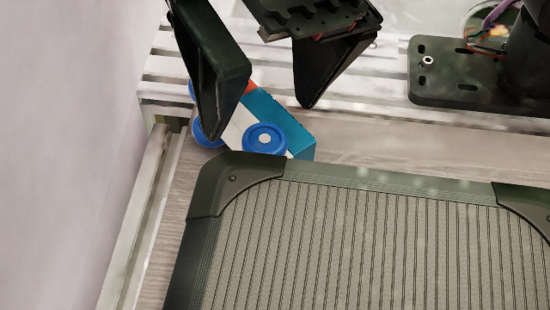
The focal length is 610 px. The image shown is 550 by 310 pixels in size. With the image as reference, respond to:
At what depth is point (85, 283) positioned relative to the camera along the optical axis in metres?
0.420

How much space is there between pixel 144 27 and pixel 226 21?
75 millimetres

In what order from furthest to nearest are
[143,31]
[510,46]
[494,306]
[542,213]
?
[143,31], [510,46], [542,213], [494,306]

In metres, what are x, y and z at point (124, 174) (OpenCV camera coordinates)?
(-0.119, 0.015, 0.479)

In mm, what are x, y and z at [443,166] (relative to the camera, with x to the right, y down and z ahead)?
(125, 9, 449)

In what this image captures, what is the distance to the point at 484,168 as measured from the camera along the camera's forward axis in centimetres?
44.9

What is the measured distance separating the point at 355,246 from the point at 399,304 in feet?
0.118

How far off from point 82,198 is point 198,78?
111mm

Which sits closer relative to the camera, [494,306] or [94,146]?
[494,306]

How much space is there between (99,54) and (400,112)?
0.231 m

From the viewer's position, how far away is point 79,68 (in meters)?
0.370

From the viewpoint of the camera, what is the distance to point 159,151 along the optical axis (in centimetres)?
50.0

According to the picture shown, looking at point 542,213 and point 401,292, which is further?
point 542,213

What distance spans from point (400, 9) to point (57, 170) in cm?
33.5

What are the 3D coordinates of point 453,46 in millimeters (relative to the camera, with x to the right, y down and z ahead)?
(148, -90, 502)

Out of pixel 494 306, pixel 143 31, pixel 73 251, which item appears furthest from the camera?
pixel 143 31

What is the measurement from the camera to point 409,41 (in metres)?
0.504

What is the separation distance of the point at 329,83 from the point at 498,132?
148 millimetres

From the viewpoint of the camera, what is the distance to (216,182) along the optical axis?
329mm

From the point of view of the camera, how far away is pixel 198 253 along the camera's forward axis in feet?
1.005

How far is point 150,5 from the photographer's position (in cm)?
50.1

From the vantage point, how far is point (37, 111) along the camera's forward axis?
1.054 ft

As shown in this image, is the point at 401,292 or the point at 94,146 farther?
the point at 94,146
